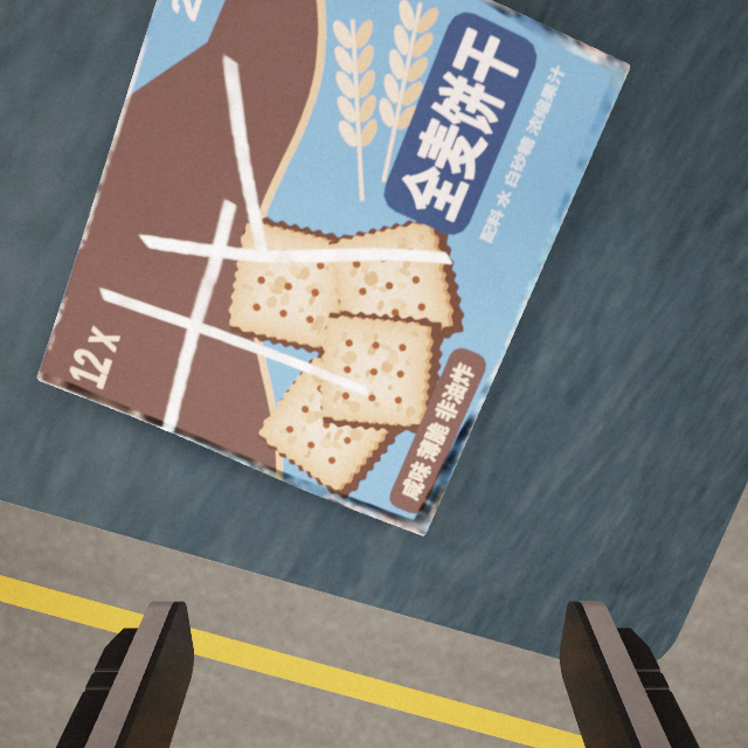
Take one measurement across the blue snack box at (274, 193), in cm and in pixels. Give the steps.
Physical span ≈ 14.2 cm
Edge pixels: (116, 128), (528, 299)
Span in the image = √((528 - 116)² + (299 - 128)²) = 446 px
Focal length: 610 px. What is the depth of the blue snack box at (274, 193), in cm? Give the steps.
Distance from the camera = focal length × physical span / span in the image = 610 × 14.2 / 446 = 19.4 cm
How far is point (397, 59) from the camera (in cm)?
18.7
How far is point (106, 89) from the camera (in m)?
0.23
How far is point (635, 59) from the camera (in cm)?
23.4
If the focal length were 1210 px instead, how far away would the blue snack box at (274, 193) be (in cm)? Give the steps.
Distance from the camera = focal length × physical span / span in the image = 1210 × 14.2 / 446 = 38.5 cm
